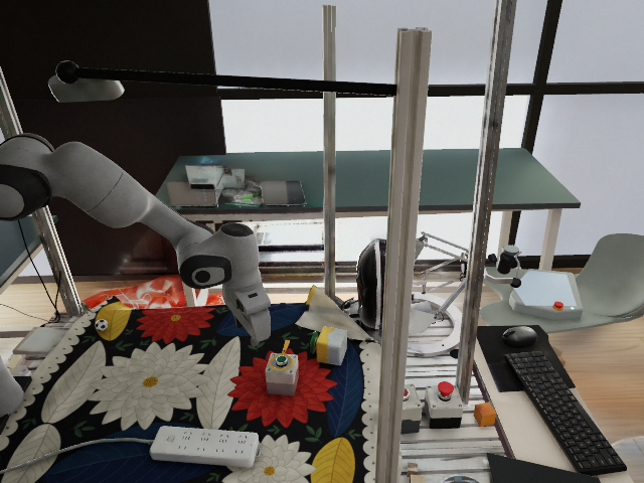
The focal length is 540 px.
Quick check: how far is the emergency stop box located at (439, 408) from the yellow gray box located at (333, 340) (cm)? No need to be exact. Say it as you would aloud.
thirty-three centimetres
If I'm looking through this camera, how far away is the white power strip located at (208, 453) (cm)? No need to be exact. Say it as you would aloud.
one hundred fourteen centimetres
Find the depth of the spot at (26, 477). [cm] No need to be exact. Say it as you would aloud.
one hundred thirteen centimetres
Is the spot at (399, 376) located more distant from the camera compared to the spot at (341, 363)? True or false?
false
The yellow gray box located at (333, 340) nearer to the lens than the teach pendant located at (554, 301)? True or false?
true
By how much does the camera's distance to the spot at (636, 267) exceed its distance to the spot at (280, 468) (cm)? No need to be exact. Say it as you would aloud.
one hundred ten centimetres
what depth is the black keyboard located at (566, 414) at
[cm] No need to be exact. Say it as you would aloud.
one hundred twenty-three centimetres
